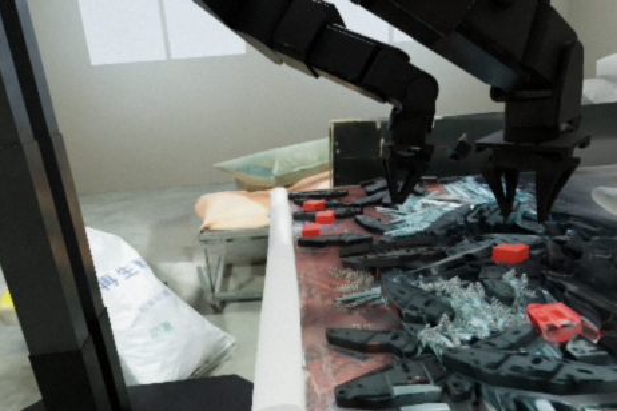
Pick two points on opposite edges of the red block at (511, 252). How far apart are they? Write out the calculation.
Physical size ≈ 4.4 cm
Edge pixels: (493, 252), (528, 252)
Size in the image = 528 - 493 = 35 px
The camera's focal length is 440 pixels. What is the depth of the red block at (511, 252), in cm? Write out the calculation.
Distance from the camera = focal length * physical size / size in the image = 440 * 4.4 / 35 = 55.3 cm
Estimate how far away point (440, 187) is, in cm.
101.4
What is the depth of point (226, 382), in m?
1.13
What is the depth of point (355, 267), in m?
0.61
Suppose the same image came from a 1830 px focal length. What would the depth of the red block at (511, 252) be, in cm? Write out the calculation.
Distance from the camera = focal length * physical size / size in the image = 1830 * 4.4 / 35 = 230.1 cm
